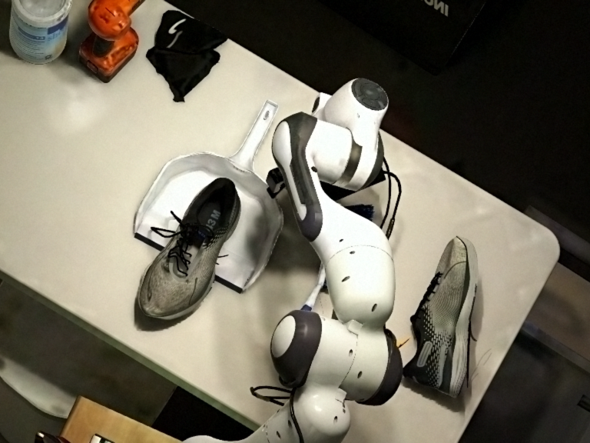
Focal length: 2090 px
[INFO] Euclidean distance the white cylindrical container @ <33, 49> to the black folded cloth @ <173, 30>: 27 cm.
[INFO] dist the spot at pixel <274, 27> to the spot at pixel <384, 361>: 175 cm.
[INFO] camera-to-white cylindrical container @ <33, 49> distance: 376 cm.
